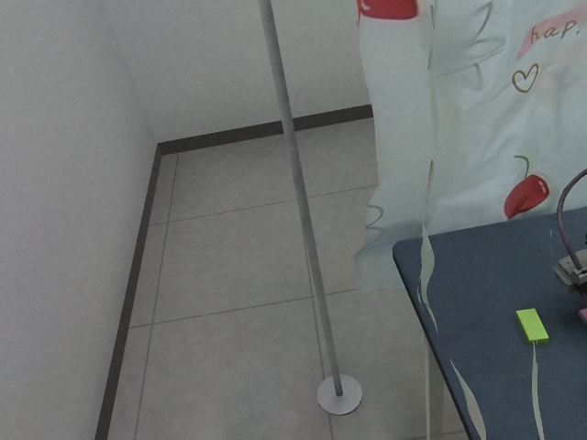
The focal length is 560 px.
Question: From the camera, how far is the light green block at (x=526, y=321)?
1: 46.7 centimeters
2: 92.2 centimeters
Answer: 2

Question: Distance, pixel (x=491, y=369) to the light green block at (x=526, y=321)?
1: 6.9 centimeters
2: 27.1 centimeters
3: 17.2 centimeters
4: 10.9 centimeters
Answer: 4

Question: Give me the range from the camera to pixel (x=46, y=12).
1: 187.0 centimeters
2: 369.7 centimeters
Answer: 1

